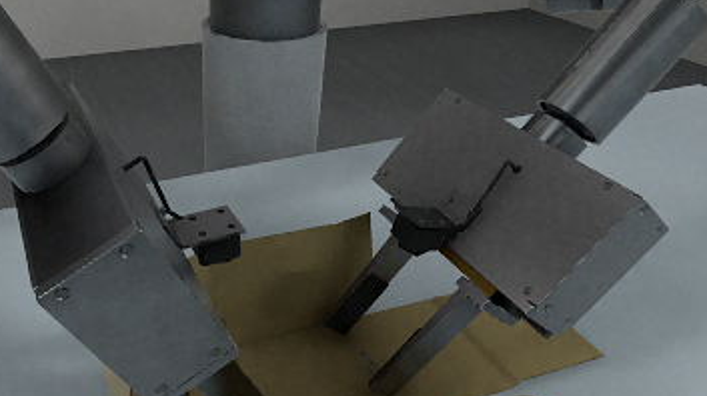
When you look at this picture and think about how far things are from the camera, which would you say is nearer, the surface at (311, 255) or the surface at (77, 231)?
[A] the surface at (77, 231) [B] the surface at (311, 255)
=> A
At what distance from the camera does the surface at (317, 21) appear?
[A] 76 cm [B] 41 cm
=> A
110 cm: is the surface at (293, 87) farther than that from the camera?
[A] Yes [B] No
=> B
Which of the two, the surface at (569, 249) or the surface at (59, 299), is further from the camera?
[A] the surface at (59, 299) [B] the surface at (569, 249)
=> B
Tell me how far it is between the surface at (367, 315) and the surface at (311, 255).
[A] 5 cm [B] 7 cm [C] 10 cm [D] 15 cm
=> B
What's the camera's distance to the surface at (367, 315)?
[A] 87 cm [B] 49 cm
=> B
